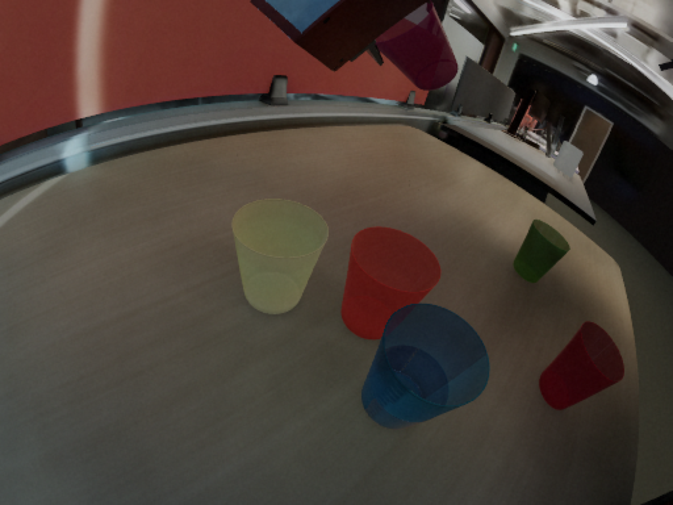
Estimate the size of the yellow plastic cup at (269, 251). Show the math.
Real span ≈ 9.8 cm
Edges: (247, 301), (292, 201)
Apparent span = √((292 - 247)² + (301 - 201)²) = 110 px
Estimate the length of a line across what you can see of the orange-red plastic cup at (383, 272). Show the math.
Real span ≈ 9.7 cm
Edges: (341, 314), (417, 239)
Apparent span = √((417 - 341)² + (314 - 239)²) = 107 px
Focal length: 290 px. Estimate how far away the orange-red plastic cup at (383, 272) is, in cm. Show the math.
Distance from the camera = focal length × real span / apparent span = 290 × 9.7 / 107 = 26.3 cm
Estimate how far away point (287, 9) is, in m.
0.109
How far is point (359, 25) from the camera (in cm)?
13.4
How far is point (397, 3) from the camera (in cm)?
12.9
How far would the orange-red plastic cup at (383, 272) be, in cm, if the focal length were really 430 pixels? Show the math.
Distance from the camera = focal length × real span / apparent span = 430 × 9.7 / 107 = 39.0 cm
